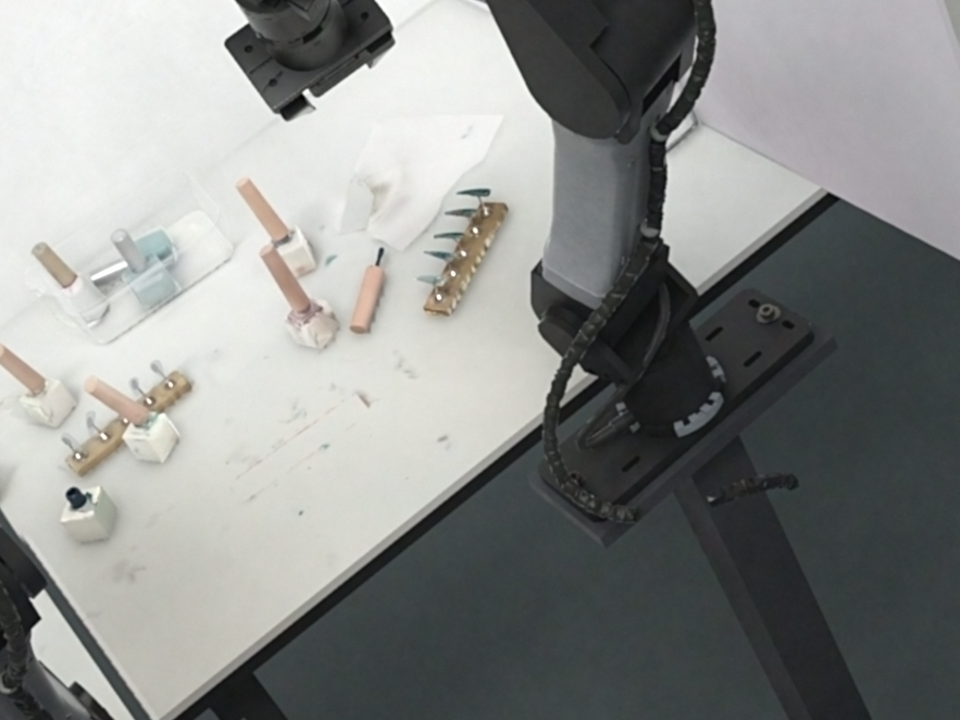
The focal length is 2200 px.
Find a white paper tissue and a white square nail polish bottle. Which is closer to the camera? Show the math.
White paper tissue: at (416, 157), depth ≈ 182.3 cm
White square nail polish bottle: at (80, 508), depth ≈ 165.0 cm
Compare the depths: 165.0 < 182.3
Closer to the camera: white square nail polish bottle
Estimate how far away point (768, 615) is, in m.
1.576
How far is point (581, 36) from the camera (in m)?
1.156
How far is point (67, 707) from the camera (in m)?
1.273
